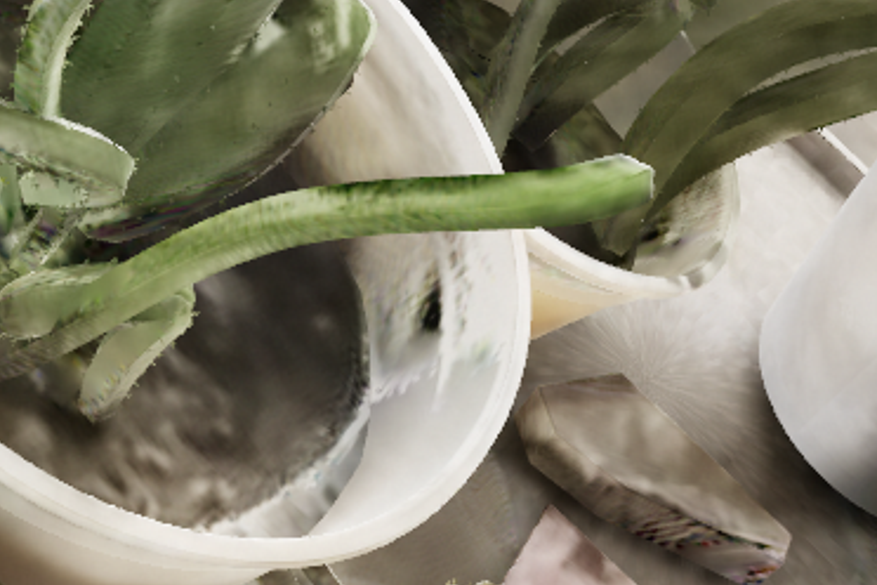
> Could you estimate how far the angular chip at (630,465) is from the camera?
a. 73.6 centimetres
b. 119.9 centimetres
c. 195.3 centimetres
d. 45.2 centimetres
d.
